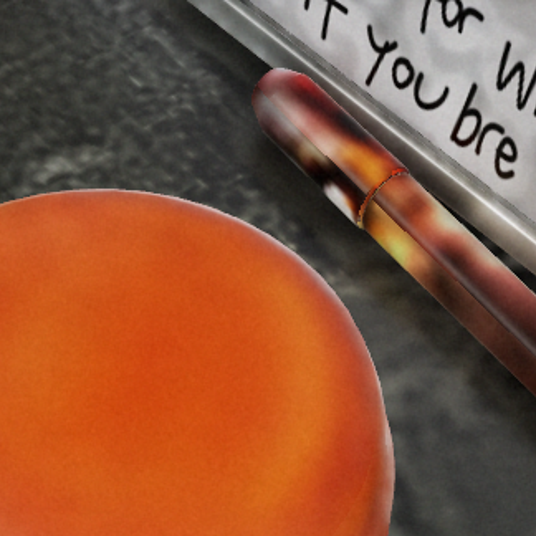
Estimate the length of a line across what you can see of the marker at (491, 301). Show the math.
Actual size ≈ 1.5 cm
Edge pixels: (466, 328), (517, 276)
Apparent size = √((517 - 466)² + (328 - 276)²) = 73 px
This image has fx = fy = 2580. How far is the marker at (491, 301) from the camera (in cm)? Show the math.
Distance from the camera = focal length × actual size / apparent size = 2580 × 1.5 / 73 = 53.0 cm
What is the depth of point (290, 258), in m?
0.329
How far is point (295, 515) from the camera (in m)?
0.304
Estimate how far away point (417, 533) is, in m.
0.513
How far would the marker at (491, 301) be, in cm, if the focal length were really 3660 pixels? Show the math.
Distance from the camera = focal length × actual size / apparent size = 3660 × 1.5 / 73 = 75.2 cm
